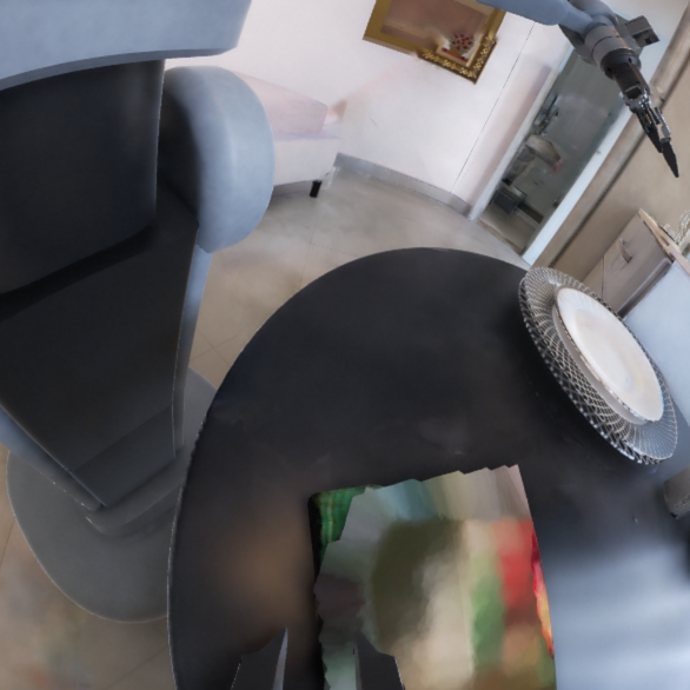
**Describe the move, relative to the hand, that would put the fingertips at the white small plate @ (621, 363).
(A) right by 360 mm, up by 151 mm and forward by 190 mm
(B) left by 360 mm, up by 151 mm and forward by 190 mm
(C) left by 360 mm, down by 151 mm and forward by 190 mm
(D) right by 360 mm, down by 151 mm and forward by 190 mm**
A

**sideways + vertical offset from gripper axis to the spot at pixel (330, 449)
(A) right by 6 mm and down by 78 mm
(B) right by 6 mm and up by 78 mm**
B

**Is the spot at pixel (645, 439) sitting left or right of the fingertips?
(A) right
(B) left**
A

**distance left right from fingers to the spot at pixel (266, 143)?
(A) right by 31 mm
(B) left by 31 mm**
B

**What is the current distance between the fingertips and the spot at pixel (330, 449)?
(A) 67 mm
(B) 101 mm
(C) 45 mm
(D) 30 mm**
B

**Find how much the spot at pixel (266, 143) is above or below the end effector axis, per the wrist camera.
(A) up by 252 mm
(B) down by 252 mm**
A

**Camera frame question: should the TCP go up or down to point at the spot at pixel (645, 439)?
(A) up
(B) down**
A

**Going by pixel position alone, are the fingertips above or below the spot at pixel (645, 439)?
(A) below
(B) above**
A

